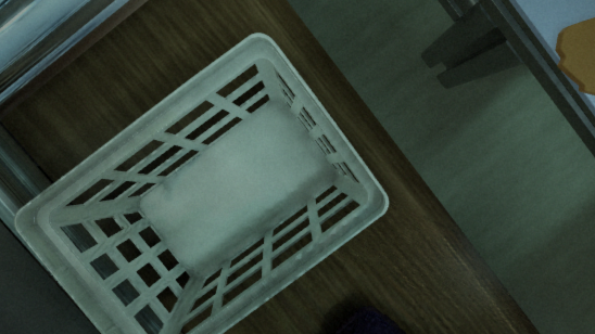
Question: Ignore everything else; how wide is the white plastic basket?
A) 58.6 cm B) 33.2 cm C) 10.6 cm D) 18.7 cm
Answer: C)

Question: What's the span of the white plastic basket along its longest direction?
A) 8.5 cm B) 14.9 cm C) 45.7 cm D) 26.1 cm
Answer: B)

